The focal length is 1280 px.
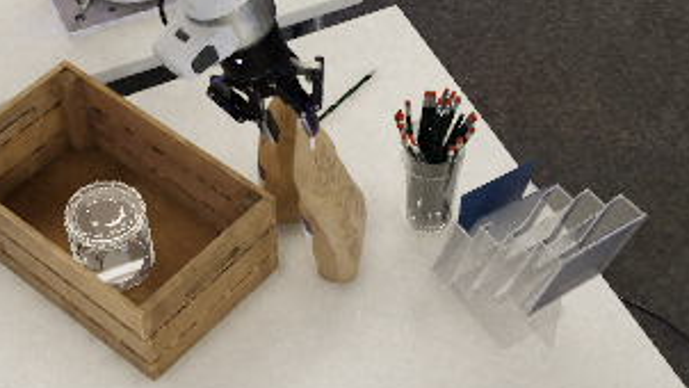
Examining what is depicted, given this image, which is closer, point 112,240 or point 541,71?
point 112,240

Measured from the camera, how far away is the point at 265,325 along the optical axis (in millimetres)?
1537

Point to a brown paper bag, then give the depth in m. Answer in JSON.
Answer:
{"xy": [318, 181], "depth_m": 1.495}

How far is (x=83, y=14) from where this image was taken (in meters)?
1.836

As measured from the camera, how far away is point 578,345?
152.1cm

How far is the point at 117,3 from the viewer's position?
1852 millimetres

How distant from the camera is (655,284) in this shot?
2478 mm

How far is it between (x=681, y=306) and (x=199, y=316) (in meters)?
1.253

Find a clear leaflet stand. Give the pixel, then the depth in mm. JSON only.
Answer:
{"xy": [514, 297], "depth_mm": 1415}

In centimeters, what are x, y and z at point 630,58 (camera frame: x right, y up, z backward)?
(63.1, 29.9, -286.7)

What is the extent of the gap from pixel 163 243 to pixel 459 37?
57.03 inches

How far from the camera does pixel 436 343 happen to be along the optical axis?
152.2 centimetres

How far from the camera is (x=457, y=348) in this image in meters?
1.518

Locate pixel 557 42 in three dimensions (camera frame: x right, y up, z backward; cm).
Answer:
(47.6, 33.8, -289.9)

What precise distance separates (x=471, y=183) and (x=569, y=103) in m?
1.158

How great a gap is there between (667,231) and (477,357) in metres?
1.160

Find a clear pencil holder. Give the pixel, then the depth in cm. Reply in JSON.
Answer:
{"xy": [430, 208], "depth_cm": 158.1}

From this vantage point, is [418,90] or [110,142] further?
[418,90]

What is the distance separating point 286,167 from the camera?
5.080 ft

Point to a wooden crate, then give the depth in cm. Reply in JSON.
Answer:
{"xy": [55, 149], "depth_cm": 168.8}

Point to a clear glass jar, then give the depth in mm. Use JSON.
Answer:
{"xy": [101, 222], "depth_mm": 1496}
